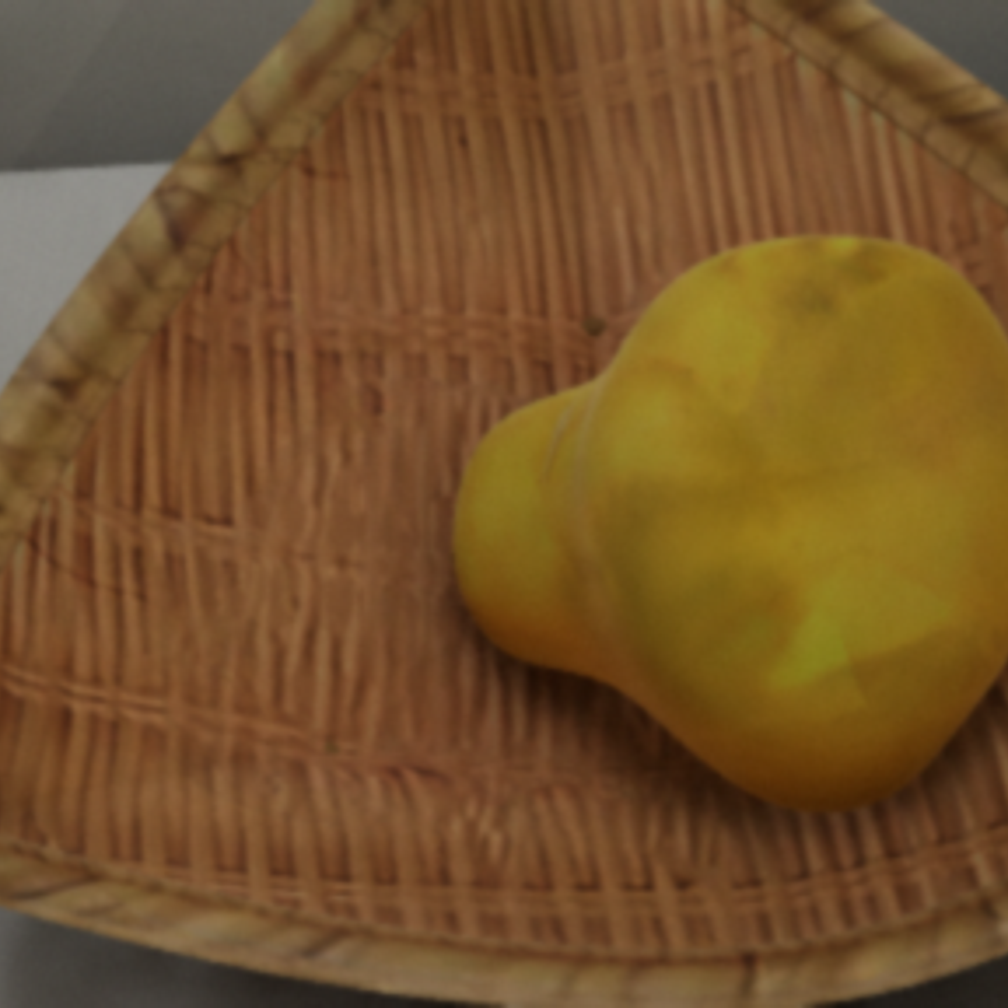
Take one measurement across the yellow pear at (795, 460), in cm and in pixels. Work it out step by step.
Physical size: about 7.0 cm
Edges: (649, 713), (918, 249)
Size in the image = sqrt((918 - 649)^2 + (713 - 249)^2) = 536 px
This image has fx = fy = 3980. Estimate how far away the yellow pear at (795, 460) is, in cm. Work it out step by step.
Depth = focal length * physical size / size in the image = 3980 * 7.0 / 536 = 52.0 cm
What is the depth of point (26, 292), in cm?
72.4
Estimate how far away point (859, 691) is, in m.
0.506
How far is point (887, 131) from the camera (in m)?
0.604
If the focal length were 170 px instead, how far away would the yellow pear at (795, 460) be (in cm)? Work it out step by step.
Depth = focal length * physical size / size in the image = 170 * 7.0 / 536 = 2.2 cm
